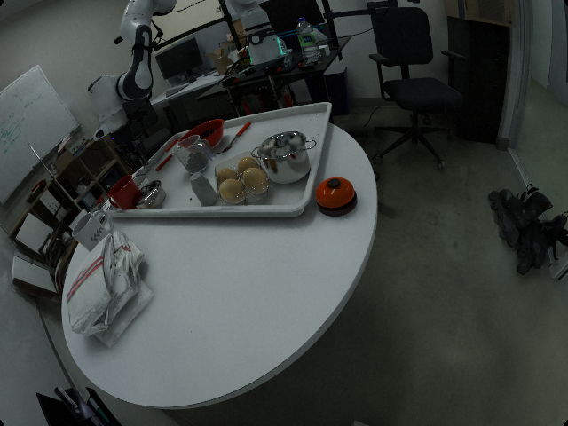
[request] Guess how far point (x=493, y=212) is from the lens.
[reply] roughly 1008 mm
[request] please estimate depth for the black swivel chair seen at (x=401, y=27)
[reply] roughly 1179 mm
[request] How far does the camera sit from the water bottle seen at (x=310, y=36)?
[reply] roughly 754 mm
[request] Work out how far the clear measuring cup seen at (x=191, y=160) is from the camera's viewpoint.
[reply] roughly 587 mm
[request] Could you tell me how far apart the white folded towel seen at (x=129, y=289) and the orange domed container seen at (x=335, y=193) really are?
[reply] roughly 388 mm
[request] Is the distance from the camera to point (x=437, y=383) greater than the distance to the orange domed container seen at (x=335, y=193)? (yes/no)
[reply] yes
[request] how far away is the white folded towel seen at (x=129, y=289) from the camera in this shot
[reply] roughly 347 mm
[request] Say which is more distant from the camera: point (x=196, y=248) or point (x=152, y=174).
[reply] point (x=152, y=174)
